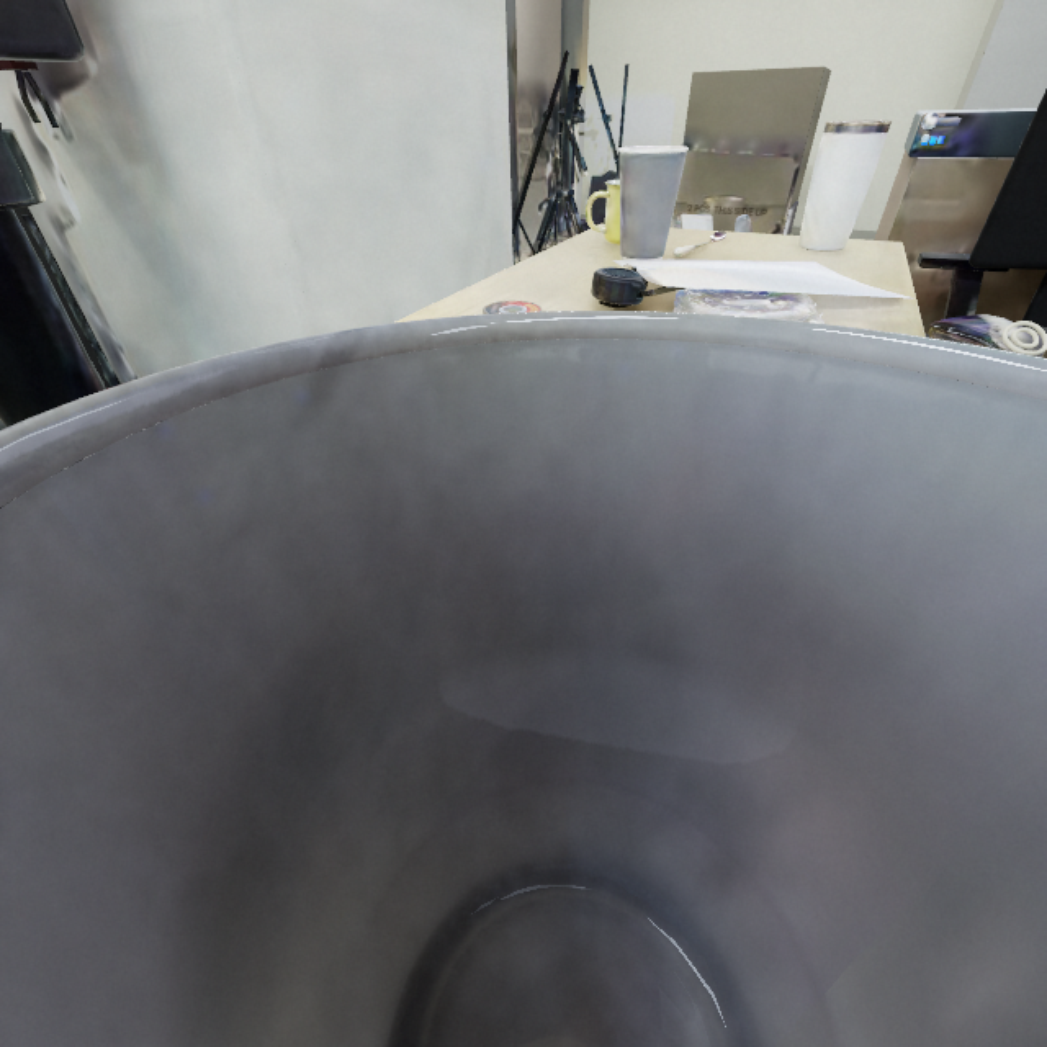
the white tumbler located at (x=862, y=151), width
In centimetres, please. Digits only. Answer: 8.2
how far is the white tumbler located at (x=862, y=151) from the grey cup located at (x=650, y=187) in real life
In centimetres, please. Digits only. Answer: 31.0
